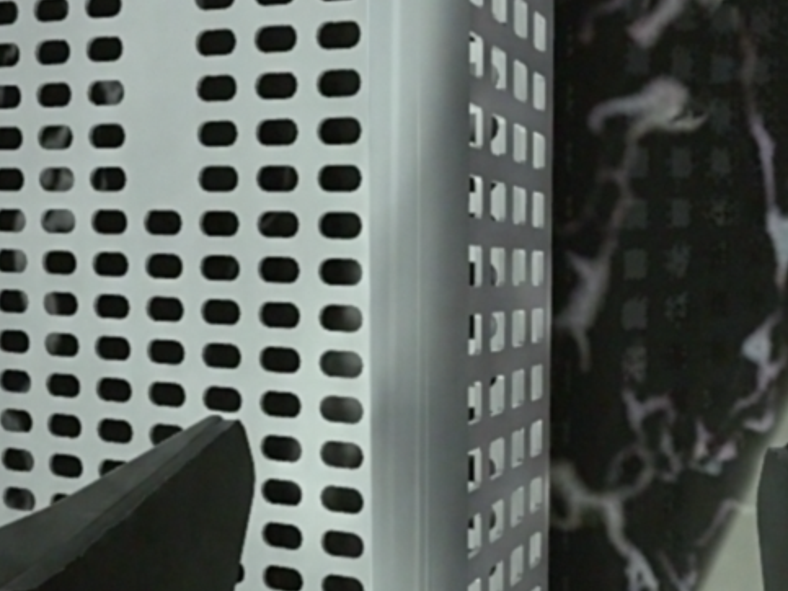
> tool tip to the white plastic basket at (411, 4), distance please
Reply in plain English.
The distance from the fingertips to the white plastic basket at (411, 4) is 5 centimeters.
> how far r the fingers from point (144, 31)
Reply in plain English.
Point (144, 31) is located 19 centimeters from the end effector's fingertips.
> how far ahead along the gripper direction is point (480, 193)
Reply in plain English.
The fingertips would draw even with point (480, 193) after a forward move of 6 centimeters.
> Does the ray from the fingers go within 5 centimeters of point (480, 193)? Yes or no?
Yes.
